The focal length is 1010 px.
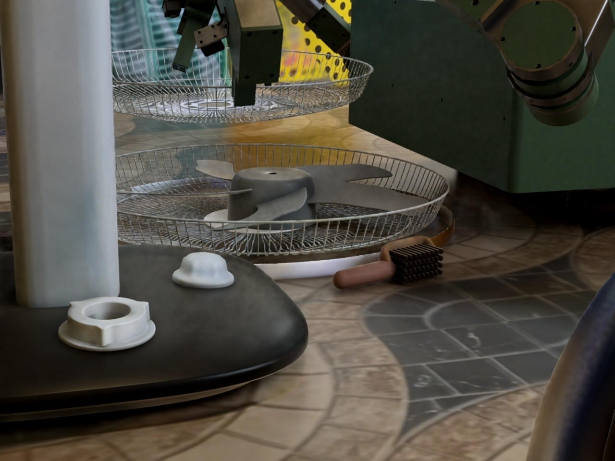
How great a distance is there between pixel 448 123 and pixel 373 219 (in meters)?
0.144

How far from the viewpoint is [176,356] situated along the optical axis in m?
0.676

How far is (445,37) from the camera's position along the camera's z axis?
1180 millimetres

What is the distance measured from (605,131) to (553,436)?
0.862 metres

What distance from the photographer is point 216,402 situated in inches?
27.08

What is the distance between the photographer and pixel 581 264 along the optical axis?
1.031m

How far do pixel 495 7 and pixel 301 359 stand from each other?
0.313 m

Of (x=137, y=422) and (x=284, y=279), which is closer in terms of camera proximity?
(x=137, y=422)

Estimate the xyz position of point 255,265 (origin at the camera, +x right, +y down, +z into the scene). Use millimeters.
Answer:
(-47, 32, 914)

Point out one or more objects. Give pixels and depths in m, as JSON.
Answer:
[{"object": "white plastic ring nut", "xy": [85, 324], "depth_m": 0.675}, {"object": "white wire fan cage", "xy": [162, 106], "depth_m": 1.332}, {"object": "white plastic round cap", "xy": [192, 275], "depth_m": 0.804}, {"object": "grey fan blades", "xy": [325, 187], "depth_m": 1.159}]

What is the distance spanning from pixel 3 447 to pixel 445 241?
591 mm

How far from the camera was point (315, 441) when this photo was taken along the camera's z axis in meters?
0.634

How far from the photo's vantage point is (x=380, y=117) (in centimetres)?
139.1

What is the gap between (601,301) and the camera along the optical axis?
0.250 meters

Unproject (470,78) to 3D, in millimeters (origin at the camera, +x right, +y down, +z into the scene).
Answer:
(182, -169, 1126)

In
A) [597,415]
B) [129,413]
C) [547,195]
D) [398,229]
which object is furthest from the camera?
[547,195]

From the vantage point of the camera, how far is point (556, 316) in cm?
87.2

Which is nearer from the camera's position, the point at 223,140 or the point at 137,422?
the point at 137,422
